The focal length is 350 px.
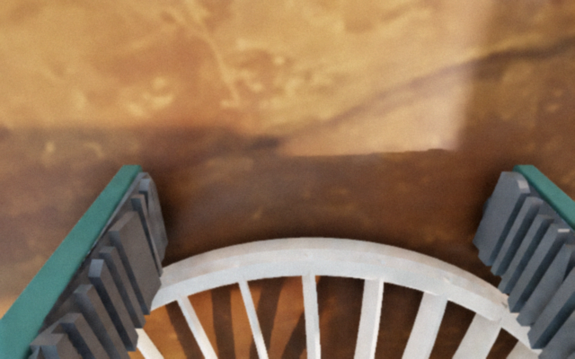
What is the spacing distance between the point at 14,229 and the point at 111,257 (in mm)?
56

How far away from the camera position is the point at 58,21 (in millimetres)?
79

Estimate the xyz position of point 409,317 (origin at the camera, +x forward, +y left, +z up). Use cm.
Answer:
(10.4, -3.6, -4.1)

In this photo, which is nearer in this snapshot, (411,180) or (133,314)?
(133,314)

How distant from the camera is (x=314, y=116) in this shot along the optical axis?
0.085 metres

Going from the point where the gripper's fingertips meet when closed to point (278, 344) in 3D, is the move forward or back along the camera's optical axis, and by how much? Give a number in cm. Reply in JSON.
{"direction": "forward", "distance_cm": 2.0}

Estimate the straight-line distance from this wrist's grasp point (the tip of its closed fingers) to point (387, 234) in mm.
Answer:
21

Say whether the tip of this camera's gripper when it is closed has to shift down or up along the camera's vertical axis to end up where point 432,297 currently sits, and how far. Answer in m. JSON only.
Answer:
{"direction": "down", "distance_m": 0.024}

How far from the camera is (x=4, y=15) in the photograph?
0.079 m

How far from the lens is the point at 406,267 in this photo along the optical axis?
89 mm

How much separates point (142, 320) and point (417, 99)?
0.258 feet

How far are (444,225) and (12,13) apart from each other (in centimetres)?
11.6

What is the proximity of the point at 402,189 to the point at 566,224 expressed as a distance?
3.4 cm

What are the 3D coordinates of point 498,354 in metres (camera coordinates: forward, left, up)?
(0.108, -0.065, -0.054)

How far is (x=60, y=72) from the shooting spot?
0.270ft

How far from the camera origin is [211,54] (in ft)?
0.266

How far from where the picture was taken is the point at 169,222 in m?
0.095

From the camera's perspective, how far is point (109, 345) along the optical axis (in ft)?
0.199

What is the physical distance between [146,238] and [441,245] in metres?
0.076

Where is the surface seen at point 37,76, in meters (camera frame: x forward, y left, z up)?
(0.083, 0.059, 0.024)

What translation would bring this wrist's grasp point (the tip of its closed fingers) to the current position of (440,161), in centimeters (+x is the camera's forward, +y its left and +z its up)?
(0.1, -2.9, 1.1)

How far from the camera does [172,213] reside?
94 millimetres

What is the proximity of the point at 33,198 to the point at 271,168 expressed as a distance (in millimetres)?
63
